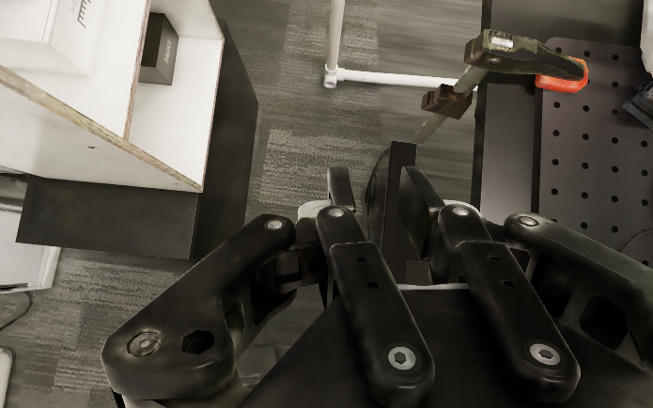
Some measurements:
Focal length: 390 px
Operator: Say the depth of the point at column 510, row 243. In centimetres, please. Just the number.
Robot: 11.6
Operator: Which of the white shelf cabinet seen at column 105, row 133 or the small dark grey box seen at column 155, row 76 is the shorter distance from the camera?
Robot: white shelf cabinet
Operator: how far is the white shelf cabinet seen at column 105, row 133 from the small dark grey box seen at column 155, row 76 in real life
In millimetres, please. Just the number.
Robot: 365
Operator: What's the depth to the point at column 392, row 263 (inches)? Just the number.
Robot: 43.0
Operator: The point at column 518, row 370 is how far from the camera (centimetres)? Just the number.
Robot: 6.7
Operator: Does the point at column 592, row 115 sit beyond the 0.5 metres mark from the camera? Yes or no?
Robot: No
